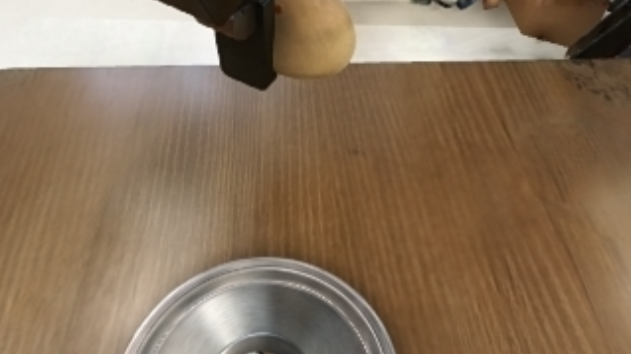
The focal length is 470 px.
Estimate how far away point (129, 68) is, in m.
0.257
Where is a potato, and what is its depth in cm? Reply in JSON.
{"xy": [313, 40], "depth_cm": 15.7}
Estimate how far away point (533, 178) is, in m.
0.229
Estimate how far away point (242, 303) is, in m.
0.180
